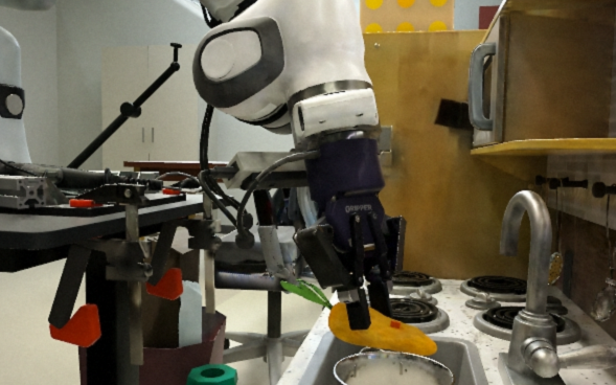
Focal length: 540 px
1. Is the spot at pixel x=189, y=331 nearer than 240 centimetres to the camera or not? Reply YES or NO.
YES
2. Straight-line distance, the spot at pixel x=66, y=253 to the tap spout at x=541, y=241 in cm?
~60.4 centimetres
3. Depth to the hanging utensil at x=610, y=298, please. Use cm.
~57.0 centimetres
